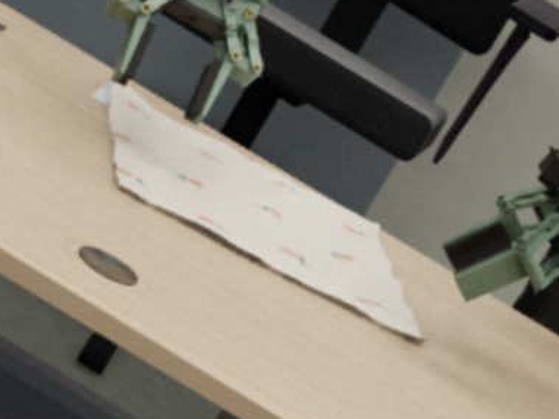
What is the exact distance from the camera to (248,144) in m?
3.81

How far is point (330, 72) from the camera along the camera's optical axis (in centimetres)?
355.7

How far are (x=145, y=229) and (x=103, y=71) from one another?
14.98 inches

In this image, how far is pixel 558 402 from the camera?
2.07m

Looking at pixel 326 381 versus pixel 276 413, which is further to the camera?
pixel 326 381

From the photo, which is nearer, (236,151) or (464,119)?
(236,151)

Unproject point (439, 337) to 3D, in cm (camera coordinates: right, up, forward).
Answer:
(12.8, -10.3, 205.0)

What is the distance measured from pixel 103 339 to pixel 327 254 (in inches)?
61.56

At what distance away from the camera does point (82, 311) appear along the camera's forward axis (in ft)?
5.53

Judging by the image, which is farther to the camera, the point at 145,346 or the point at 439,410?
the point at 439,410

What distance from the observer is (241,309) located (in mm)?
1842

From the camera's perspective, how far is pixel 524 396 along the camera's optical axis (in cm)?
202.9

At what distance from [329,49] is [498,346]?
166.7 cm

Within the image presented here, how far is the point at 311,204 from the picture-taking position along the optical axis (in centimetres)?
219.2

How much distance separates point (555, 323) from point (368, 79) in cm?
109.7

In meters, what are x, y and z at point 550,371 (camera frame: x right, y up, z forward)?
(0.227, -0.135, 2.137)

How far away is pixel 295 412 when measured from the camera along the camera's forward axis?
170.6 cm

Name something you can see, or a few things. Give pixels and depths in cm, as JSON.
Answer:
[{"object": "white cloth", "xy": [338, 239], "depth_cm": 213.6}]
